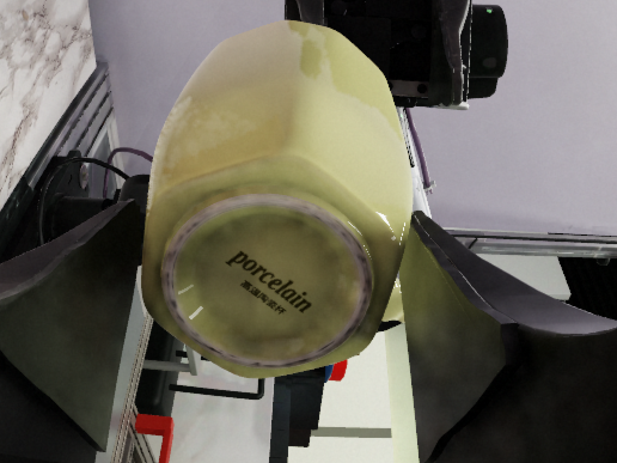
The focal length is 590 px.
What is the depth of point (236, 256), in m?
0.129
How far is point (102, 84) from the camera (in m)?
0.800
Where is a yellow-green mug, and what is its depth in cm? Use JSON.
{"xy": [321, 138], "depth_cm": 12.5}
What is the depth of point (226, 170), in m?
0.119
